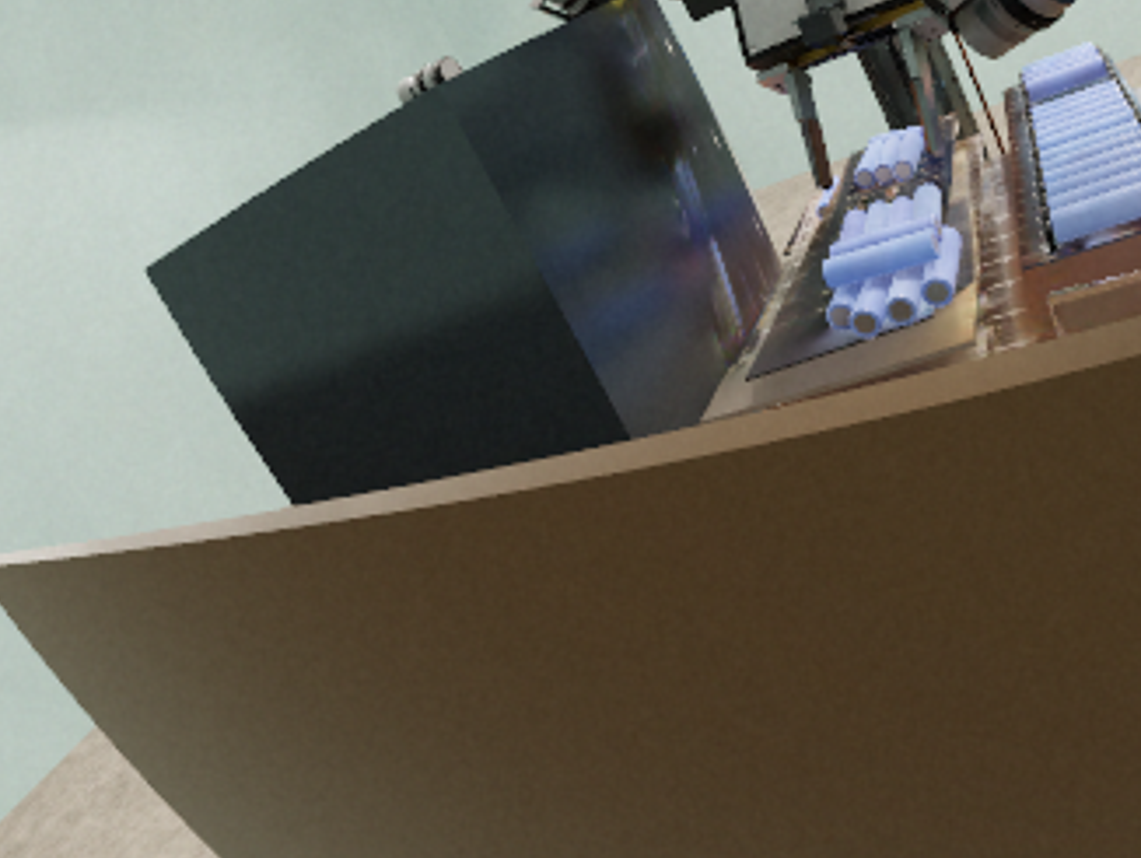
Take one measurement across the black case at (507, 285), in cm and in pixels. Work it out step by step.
True size: about 40.7 cm
Edge pixels: (238, 420), (741, 168)
Size in the image = sqrt((741 - 238)^2 + (420 - 168)^2) = 563 px
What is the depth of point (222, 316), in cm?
59.5
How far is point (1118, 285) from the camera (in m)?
0.399
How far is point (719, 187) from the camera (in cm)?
65.8
